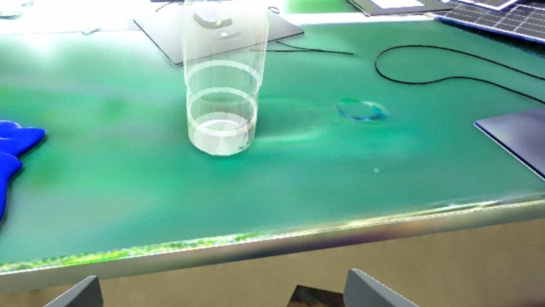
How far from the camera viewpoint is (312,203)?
11.18 inches

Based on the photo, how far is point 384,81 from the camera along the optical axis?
1.505 ft

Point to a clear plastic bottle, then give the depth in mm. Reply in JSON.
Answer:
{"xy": [221, 2], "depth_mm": 218}

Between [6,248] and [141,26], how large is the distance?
15.35 inches

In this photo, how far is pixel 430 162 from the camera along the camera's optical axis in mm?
348

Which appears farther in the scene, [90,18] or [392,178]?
[90,18]

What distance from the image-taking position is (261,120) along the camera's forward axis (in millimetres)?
361

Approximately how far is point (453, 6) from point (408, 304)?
0.749 m

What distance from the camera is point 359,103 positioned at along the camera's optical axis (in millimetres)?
412

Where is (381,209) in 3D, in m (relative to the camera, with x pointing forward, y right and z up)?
(0.292, 0.094, -0.051)

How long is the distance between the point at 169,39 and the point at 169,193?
293 mm

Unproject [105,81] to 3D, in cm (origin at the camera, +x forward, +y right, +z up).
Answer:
(37.5, -21.3, 9.0)

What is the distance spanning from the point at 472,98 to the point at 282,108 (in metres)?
0.255

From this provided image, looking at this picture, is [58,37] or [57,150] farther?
[58,37]

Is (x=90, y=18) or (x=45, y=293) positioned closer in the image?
(x=90, y=18)

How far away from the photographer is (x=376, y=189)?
1.011 feet

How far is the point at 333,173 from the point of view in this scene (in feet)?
1.035

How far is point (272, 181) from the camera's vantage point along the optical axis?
0.971 feet
